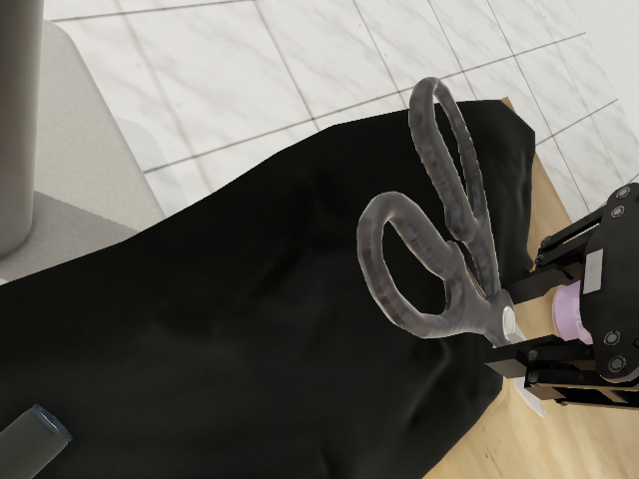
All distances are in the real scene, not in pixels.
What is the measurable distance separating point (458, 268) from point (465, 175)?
0.170 ft

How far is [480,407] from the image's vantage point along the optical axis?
1.092 feet

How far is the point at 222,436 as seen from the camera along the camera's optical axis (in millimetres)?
223

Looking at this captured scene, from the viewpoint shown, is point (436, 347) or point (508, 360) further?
point (436, 347)

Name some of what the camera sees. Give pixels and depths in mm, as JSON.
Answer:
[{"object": "black handled scissors", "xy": [475, 300], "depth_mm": 201}, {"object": "small black cylinder", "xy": [36, 448], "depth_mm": 179}]

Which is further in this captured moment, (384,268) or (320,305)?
(320,305)

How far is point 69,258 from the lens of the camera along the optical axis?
73.0cm

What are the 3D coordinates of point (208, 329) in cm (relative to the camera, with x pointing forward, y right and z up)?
(24.4, -5.5, -4.5)

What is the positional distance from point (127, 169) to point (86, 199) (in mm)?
81

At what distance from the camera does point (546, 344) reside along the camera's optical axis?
7.78 inches

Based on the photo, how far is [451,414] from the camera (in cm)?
31.2

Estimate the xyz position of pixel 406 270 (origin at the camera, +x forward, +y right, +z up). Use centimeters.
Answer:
(30.6, 5.6, -2.0)

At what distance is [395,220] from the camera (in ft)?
0.53

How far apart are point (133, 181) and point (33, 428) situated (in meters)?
0.68

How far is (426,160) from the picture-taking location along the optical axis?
0.609 ft

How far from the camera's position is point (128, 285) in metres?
0.23

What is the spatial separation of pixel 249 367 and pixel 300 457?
0.162ft

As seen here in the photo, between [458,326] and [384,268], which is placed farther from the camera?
[458,326]
